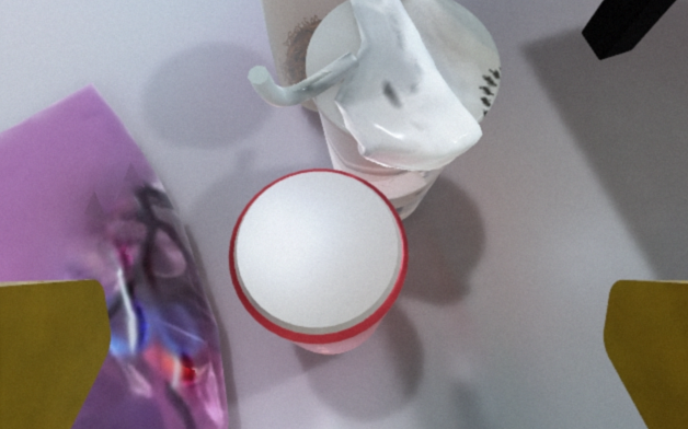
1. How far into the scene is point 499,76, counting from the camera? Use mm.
About 180 mm.
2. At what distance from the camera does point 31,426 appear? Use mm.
About 64 mm.
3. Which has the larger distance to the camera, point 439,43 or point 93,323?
Point 439,43.
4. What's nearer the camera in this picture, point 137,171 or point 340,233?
Point 340,233.
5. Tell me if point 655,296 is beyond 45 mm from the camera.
Yes.
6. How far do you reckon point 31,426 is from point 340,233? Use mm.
About 109 mm.
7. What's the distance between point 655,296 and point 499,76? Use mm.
About 129 mm.
